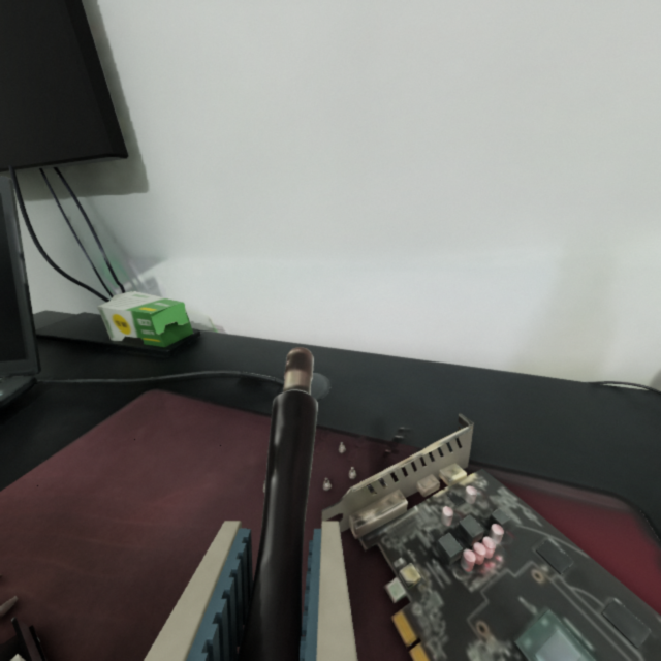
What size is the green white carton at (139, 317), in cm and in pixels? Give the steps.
Real size ~ 13.5 cm
Opposite edges: (99, 312), (191, 324)
Apparent size = sqrt((191 - 99)**2 + (324 - 312)**2) = 93 px
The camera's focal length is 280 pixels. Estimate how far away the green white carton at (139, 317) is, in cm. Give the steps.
Depth = focal length * real size / apparent size = 280 * 13.5 / 93 = 40.6 cm
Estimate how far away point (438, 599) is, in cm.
14.6
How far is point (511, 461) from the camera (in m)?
0.23
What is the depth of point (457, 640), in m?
0.13
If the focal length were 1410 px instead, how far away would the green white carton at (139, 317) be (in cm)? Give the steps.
Depth = focal length * real size / apparent size = 1410 * 13.5 / 93 = 204.7 cm
